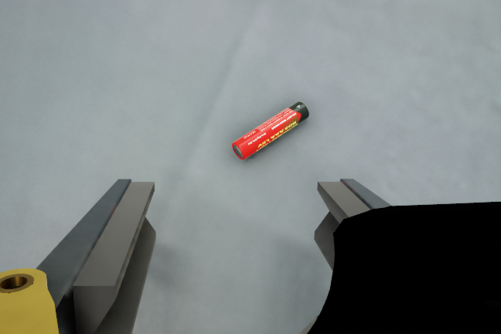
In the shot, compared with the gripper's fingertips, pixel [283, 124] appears higher.
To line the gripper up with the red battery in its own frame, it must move 15 mm up.
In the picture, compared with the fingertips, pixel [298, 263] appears lower.
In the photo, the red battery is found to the right of the gripper.
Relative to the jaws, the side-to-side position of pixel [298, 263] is 34 mm right.
